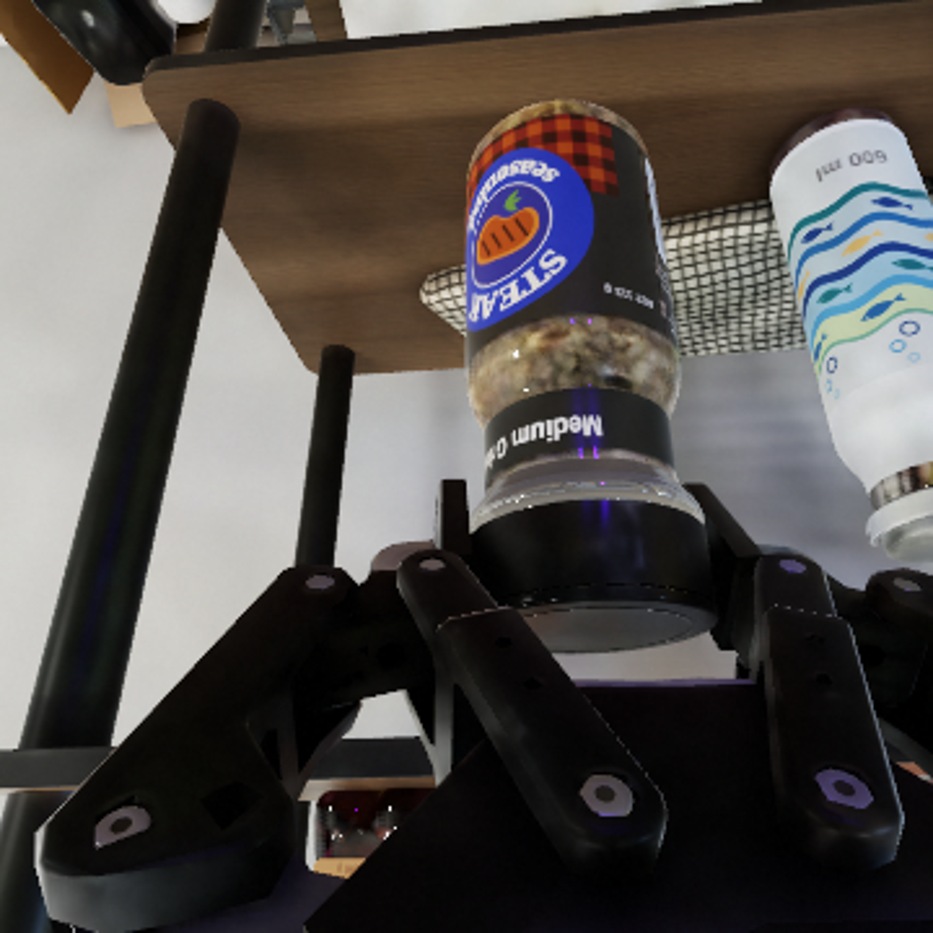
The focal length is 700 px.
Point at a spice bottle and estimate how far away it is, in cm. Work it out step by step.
Position in the image: (581, 216)
Endpoints: (466, 317), (673, 312)
Size in the image = √((673 - 466)² + (317 - 312)²) = 207 px
Real size ≈ 4.8 cm
Distance from the camera = focal length × real size / size in the image = 700 × 4.8 / 207 = 16.2 cm
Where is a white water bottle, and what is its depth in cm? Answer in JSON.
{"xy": [846, 182], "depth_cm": 37.8}
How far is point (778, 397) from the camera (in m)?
0.699
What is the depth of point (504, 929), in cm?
6.4
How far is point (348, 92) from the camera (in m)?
0.388
